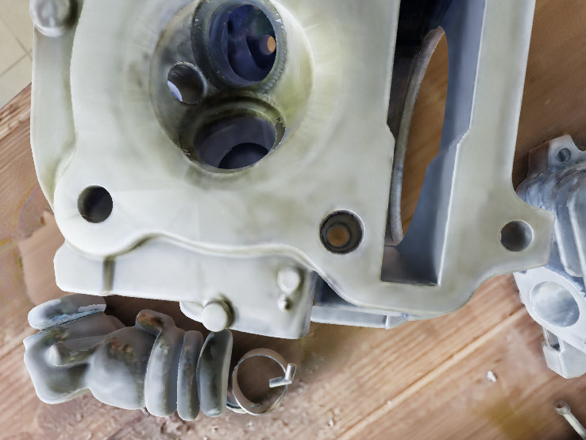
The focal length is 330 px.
The distance from the camera to the intake elbow at pixel (184,365) exceeds that to pixel (137,236) by 5 centimetres.
Depth-wise, of pixel (216,97) and pixel (86,381), the nearer is pixel (216,97).
From where the picture was taken, pixel (224,74) is about 10 centimetres away.
The distance of pixel (137,236) from the intake elbow at pixel (184,365) is about 8 centimetres.
From where the picture was taken, pixel (310,175) is about 8 centimetres away.
The real-world distance between pixel (86,381) and pixel (224,74) is approximately 13 centimetres.
